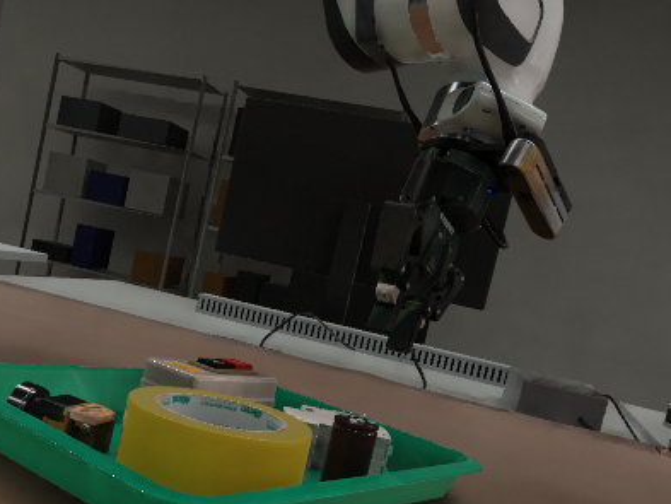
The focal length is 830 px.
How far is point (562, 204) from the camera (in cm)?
71.2
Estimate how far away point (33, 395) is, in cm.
51.8
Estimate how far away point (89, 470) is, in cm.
42.6
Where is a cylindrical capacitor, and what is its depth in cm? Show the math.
Pixel: (342, 458)
Edge pixels: (327, 444), (372, 454)
Apparent size = √((372 - 327)² + (454 - 444)²) = 46 px
Actual size ≈ 2.9 cm
Distance = focal length × actual size / apparent size = 830 × 2.9 / 46 = 52.3 cm
